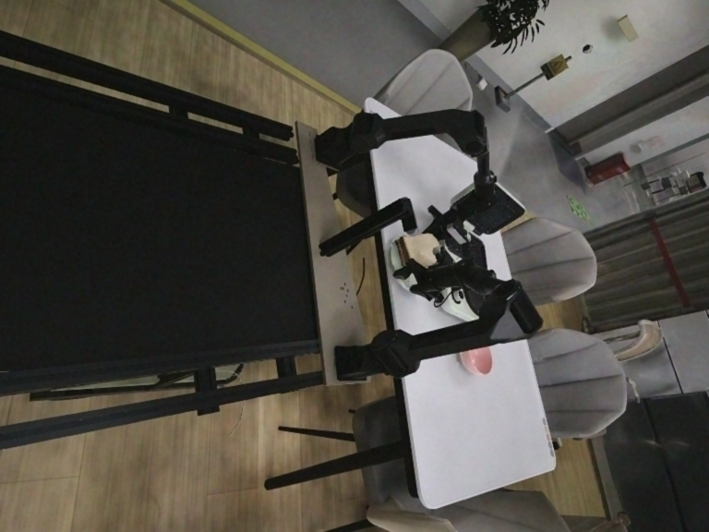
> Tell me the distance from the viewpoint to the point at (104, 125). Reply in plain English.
It's 841 millimeters away.
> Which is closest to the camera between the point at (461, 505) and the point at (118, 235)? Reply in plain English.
That would be the point at (118, 235).
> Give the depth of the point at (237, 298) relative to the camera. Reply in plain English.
The depth is 917 millimeters.
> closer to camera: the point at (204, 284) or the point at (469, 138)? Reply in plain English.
That would be the point at (204, 284).
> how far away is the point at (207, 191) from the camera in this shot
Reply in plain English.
Estimated at 953 millimeters.
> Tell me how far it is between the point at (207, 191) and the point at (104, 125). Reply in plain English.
It comes to 224 millimeters.
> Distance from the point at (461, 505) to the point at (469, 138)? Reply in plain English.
That's roughly 1188 millimeters.
